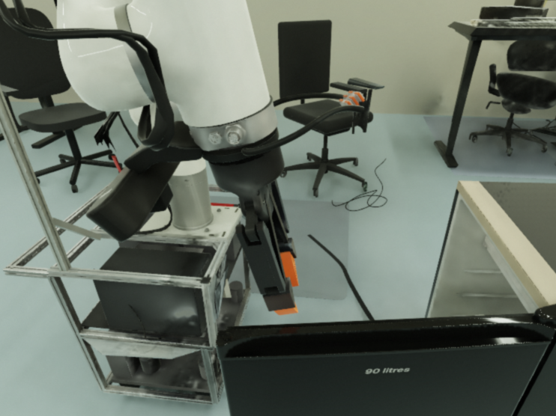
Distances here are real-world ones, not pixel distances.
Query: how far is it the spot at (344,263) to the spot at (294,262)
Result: 145.6 cm
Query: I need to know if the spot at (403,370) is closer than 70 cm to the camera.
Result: Yes
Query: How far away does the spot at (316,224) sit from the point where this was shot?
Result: 225.5 cm
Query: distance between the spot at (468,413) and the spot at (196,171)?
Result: 84.1 cm
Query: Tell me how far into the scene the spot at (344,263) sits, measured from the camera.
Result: 191.8 cm
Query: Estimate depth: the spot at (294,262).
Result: 51.6 cm
